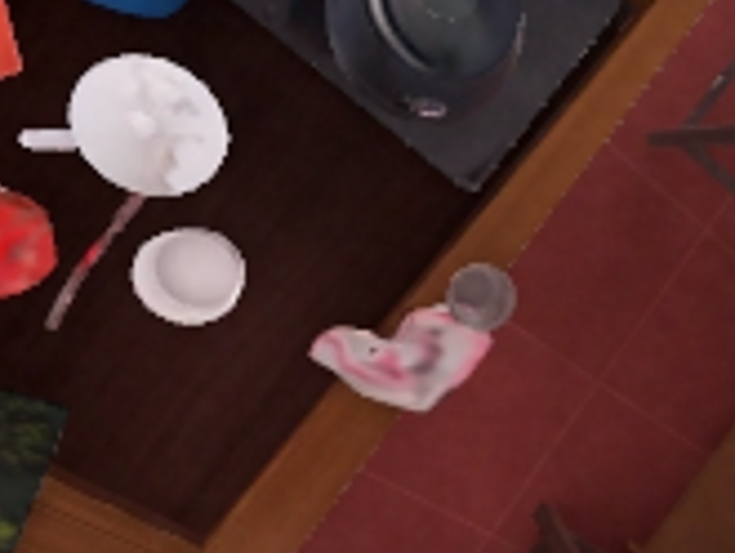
farther from camera (the surface at (420, 28) vs the surface at (532, 2)): surface at (532, 2)
the surface at (465, 158) z distance from camera (centimetres): 68
3D distance between the surface at (420, 28) and the surface at (532, 2) (centimetres): 20
depth to the surface at (189, 247) (centimetres): 71
measured distance the surface at (189, 247) to the surface at (465, 158) (centimetres): 25
